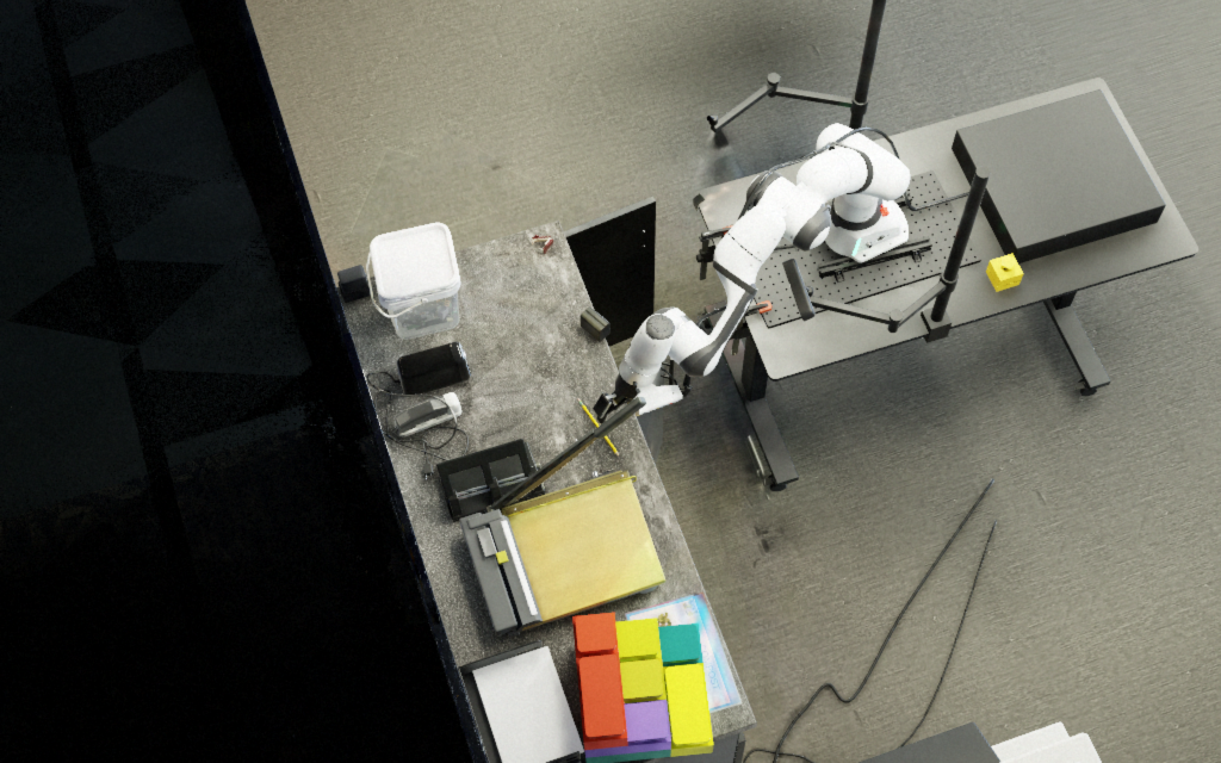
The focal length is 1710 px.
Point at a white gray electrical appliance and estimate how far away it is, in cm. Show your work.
Pixel: (408, 426)
Opposite edges: (394, 426), (446, 406)
Size in the image = √((446 - 394)² + (426 - 406)²) = 56 px
True size ≈ 14.2 cm
Distance from the camera = focal length × true size / size in the image = 1710 × 14.2 / 56 = 433.6 cm
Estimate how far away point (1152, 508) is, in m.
5.05
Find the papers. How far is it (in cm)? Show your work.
Pixel: (508, 696)
Opposite edges: (490, 724), (566, 698)
Size in the image = √((566 - 490)² + (724 - 698)²) = 80 px
True size ≈ 17.9 cm
Distance from the camera = focal length × true size / size in the image = 1710 × 17.9 / 80 = 382.6 cm
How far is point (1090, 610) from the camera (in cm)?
491.2
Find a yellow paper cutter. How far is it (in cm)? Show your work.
Pixel: (526, 560)
Opposite edges: (468, 551), (636, 496)
Size in the image = √((636 - 468)² + (551 - 496)²) = 177 px
True size ≈ 42.4 cm
Distance from the camera = focal length × true size / size in the image = 1710 × 42.4 / 177 = 409.6 cm
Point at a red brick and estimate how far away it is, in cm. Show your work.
Pixel: (597, 687)
Opposite edges: (597, 655), (606, 747)
Size in the image = √((606 - 597)² + (747 - 655)²) = 92 px
True size ≈ 19.9 cm
Distance from the camera = focal length × true size / size in the image = 1710 × 19.9 / 92 = 369.9 cm
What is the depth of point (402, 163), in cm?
564.8
